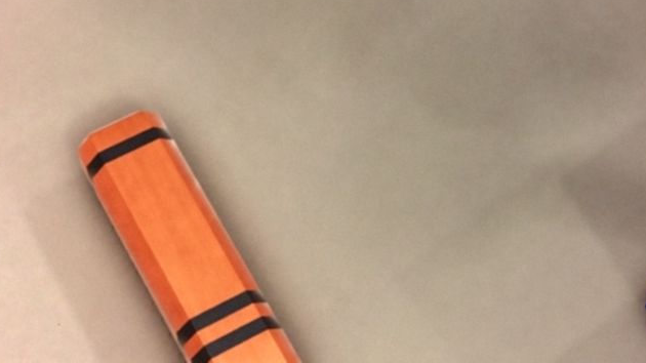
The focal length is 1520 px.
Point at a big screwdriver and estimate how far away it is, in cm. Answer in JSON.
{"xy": [202, 323], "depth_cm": 28.8}
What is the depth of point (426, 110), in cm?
32.9
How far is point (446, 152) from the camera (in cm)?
32.4
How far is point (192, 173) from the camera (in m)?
0.306
